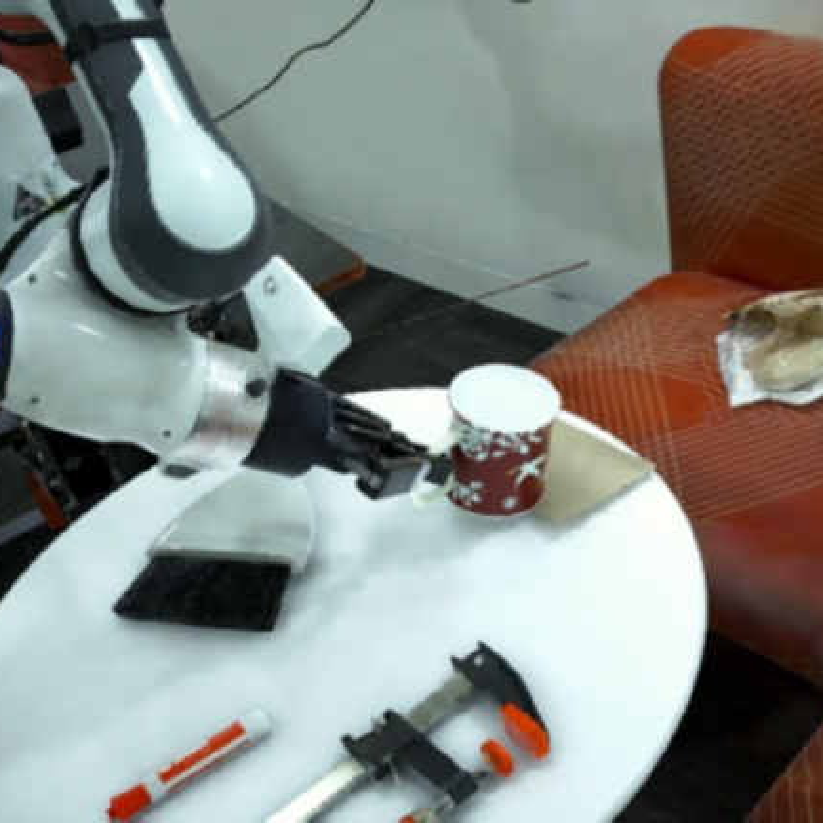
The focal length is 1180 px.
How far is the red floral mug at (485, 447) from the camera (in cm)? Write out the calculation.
True size: about 12.7 cm
Edges: (473, 513), (502, 363)
Size in pixels = sqrt((502 - 473)^2 + (513 - 363)^2) = 153 px
Distance = focal length * true size / size in pixels = 1180 * 12.7 / 153 = 97.9 cm
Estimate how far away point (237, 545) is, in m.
0.978
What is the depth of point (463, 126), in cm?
240.8
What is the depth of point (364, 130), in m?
2.648
